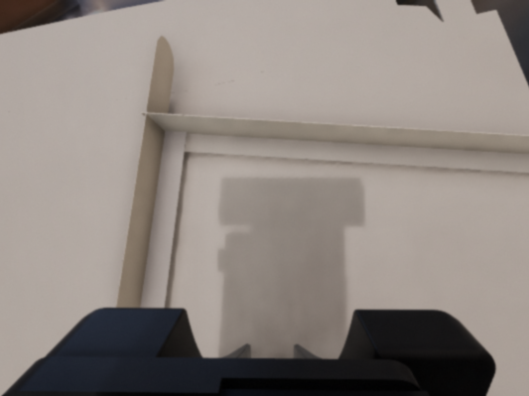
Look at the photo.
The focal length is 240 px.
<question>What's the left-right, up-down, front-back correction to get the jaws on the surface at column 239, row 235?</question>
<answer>Move the gripper 2.2 cm to the left, 5.5 cm up and 3.9 cm forward.</answer>
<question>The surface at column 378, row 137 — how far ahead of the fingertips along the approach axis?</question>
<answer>5.3 cm or so.</answer>
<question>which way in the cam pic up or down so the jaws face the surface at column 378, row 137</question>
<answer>Up.</answer>
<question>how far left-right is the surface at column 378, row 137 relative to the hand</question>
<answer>My estimate is 6.8 cm to the right.</answer>
